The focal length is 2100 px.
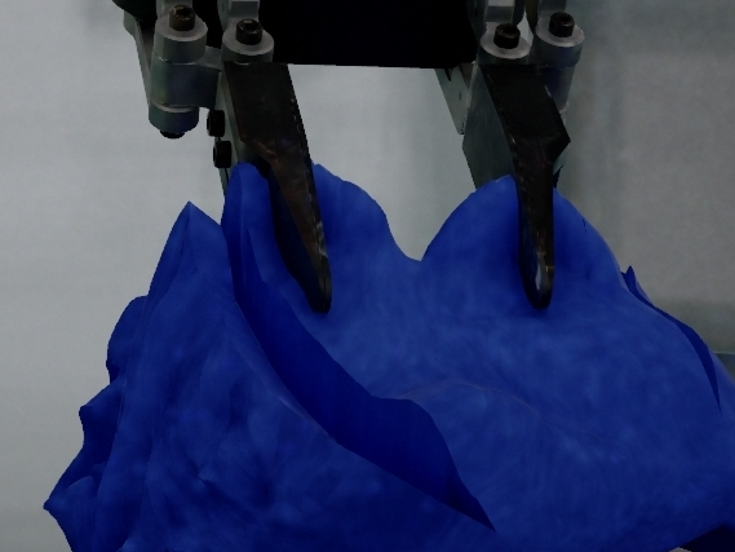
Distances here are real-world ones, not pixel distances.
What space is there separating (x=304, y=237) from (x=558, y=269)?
5.0 centimetres

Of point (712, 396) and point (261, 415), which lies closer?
point (261, 415)

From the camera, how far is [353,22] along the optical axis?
1.436 ft

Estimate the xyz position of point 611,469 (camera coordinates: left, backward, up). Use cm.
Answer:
(-4.1, -35.0, -3.2)

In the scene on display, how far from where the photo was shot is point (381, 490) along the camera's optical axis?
1.096ft

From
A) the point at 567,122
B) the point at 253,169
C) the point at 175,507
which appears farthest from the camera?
the point at 567,122

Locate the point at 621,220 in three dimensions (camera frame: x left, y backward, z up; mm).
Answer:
(-111, -913, 24)

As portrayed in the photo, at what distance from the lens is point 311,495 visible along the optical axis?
33.6 centimetres

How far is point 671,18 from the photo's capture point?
0.887 m

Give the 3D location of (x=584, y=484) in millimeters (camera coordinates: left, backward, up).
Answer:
(-36, -345, -34)

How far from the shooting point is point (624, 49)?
0.894 metres

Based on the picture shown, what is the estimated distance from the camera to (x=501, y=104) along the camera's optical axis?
1.317 ft

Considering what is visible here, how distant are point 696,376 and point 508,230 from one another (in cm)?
4.3

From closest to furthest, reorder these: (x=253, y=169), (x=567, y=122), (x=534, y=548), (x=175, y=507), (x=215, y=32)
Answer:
(x=534, y=548) < (x=175, y=507) < (x=253, y=169) < (x=215, y=32) < (x=567, y=122)

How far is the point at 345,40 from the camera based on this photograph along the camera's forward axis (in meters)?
0.440

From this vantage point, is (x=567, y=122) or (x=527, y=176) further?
(x=567, y=122)

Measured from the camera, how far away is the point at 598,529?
0.343 m

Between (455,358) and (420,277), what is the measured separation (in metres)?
0.024

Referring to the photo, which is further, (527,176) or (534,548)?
(527,176)

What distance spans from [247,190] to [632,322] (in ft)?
0.241

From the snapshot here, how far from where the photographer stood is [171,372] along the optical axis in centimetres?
36.9

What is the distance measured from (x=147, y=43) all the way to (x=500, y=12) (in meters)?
0.076

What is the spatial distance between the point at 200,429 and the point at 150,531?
0.064ft
